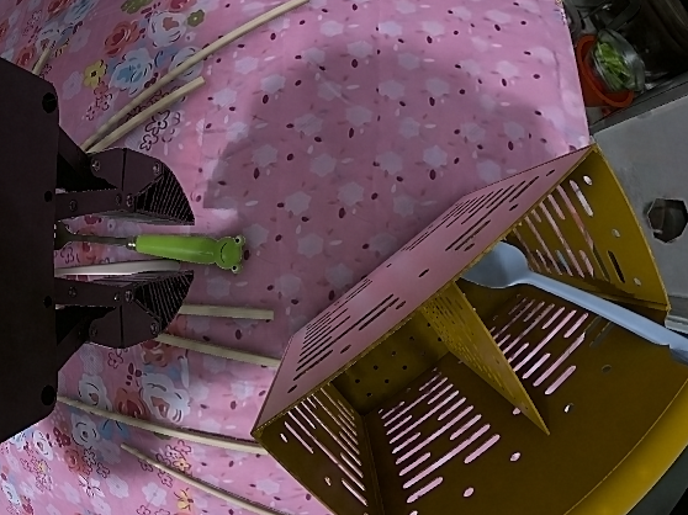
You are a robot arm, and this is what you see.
Can you tell how far pixel (333, 72) is from the camera? Reply in plain English. 224 mm.
Can you tell how far pixel (585, 93) is from the camera? Reply in plain English. 829 mm.
Can you tell how far the perforated utensil holder seen at (596, 482) is from the camera? Reply in plain English. 73 mm.
